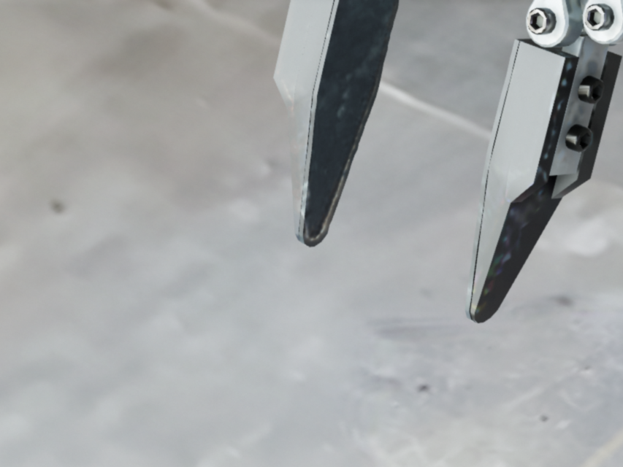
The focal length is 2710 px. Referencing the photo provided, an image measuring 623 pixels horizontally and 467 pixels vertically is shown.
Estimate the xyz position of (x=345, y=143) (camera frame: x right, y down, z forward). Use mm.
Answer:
(7, -19, 576)

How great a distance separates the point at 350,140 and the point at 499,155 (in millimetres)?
52

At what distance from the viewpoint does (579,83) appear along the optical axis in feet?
1.736

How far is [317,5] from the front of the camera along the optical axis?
1.840 ft

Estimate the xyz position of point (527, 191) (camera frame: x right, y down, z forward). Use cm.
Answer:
(4.2, -0.8, 53.2)

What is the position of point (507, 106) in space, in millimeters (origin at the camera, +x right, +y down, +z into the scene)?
(39, -25, 531)

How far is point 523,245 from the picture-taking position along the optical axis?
21.52 inches

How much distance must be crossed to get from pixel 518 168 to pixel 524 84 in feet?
0.055

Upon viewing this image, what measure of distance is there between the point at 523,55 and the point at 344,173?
2.57 inches

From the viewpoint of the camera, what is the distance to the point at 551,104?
1.721 ft

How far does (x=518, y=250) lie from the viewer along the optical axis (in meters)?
0.546

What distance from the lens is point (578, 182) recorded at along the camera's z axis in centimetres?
54.3

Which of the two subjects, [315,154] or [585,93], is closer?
[585,93]

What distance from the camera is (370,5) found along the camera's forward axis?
566 millimetres

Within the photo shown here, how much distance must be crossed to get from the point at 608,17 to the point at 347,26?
71mm

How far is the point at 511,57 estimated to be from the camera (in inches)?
20.86

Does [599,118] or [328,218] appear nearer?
[599,118]

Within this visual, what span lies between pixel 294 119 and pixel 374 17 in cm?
2.7

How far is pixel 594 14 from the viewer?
514mm

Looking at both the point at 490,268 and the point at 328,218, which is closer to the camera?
the point at 490,268

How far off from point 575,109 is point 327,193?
68mm
